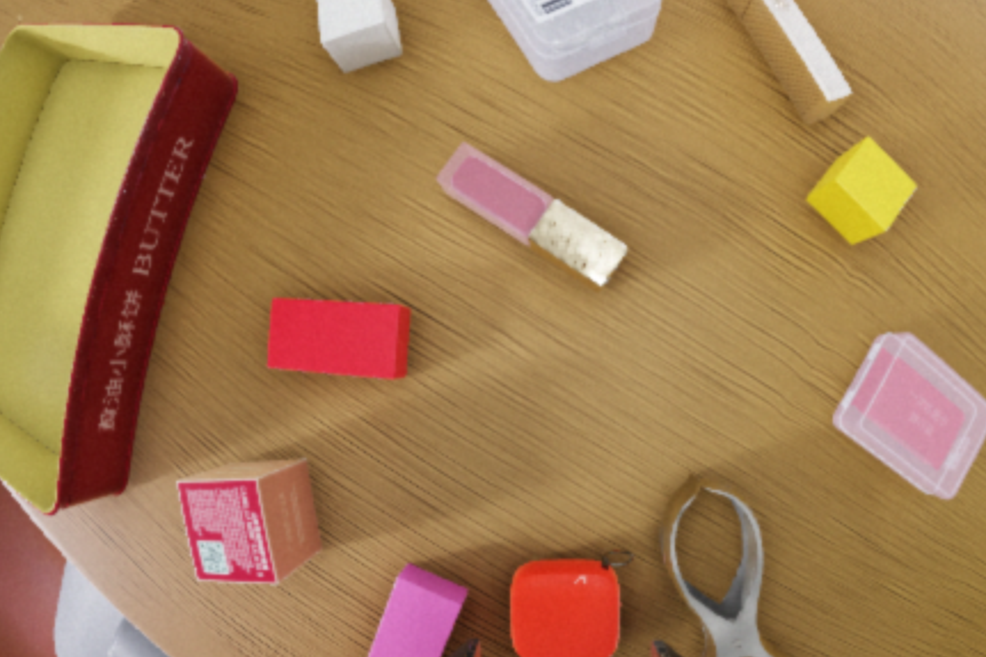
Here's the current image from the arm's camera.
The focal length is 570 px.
You point straight at the small translucent case at [927, 408] after moving 15.7 centimetres right and 8.3 centimetres up.
Relative to where the gripper currently aims, the striped lipstick tube lies 10.4 centimetres right and 24.2 centimetres up.
Of the two candidates, the pink lip gloss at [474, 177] and the carton box at [271, 527], the one nearest the TCP is the carton box.
The red rounded square case at [570, 621] is located 2.8 centimetres from the end effector's fingertips.
The horizontal and vertical correction to target the pink block at [401, 639] is 7.2 centimetres left and 1.8 centimetres down.
To line the gripper up with point [24, 143] in its own frame, it must move 24.3 centimetres up.
The separation between the fingertips and point [794, 72] measures 25.8 centimetres.
